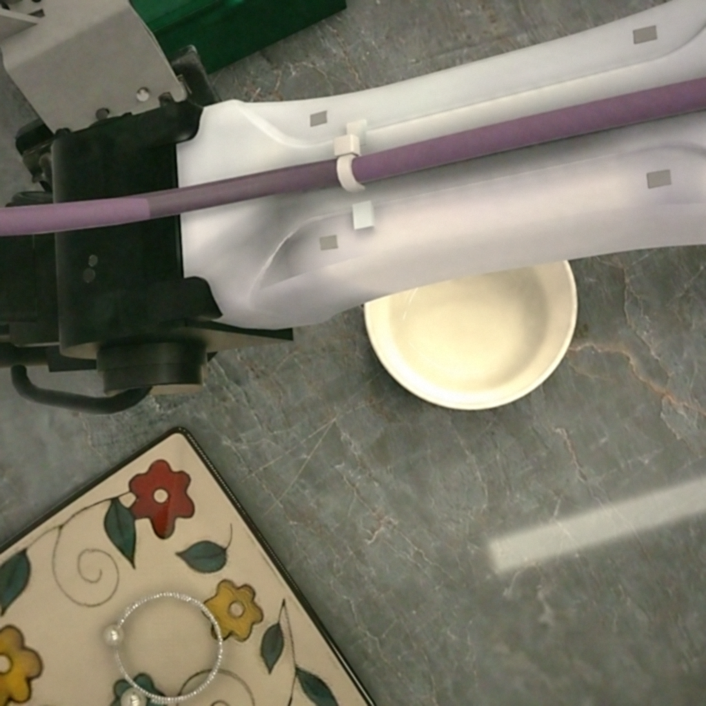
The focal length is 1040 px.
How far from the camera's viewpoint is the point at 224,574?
0.62 metres

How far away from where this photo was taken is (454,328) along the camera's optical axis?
627mm

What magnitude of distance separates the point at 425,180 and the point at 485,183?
0.051ft

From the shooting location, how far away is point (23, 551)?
0.62 m

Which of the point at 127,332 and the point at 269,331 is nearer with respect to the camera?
the point at 127,332

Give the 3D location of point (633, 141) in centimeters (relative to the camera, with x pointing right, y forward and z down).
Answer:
(6.3, 23.2, -4.7)

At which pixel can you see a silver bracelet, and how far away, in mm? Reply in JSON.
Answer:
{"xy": [109, 635], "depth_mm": 609}

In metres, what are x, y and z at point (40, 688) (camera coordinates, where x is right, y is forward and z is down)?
(-0.189, 0.626, 0.202)

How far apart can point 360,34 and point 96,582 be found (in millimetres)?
378

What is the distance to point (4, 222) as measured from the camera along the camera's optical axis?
247mm

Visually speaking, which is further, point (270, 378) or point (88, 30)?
point (270, 378)

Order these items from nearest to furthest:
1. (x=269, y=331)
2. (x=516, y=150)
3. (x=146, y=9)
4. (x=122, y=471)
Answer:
(x=516, y=150)
(x=269, y=331)
(x=146, y=9)
(x=122, y=471)

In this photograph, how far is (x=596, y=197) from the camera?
0.780 feet

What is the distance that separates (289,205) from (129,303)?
0.06 m

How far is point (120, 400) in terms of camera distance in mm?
318

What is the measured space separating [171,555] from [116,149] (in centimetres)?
37.2

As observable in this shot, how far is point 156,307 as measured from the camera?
29.3 cm

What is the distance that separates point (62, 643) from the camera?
2.061 feet
